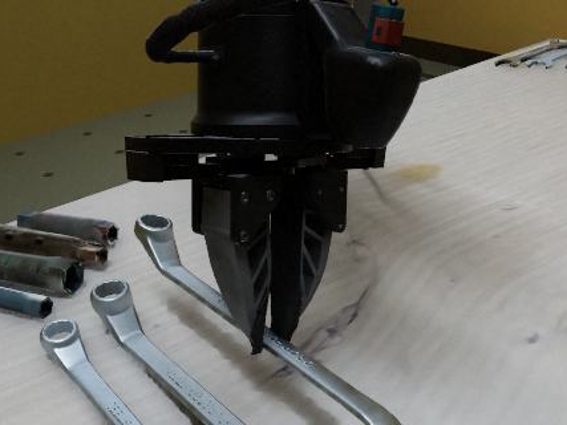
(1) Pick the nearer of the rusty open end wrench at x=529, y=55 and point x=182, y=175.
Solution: point x=182, y=175
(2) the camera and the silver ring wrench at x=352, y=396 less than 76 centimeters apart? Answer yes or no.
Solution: yes
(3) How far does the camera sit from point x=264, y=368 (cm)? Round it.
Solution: 40 centimeters
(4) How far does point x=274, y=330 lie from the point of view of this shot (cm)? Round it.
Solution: 35 centimeters
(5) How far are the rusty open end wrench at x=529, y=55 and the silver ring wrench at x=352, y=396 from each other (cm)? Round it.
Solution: 73 centimeters
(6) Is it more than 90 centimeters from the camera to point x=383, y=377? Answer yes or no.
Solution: no
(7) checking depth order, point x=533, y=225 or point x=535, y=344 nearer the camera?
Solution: point x=535, y=344
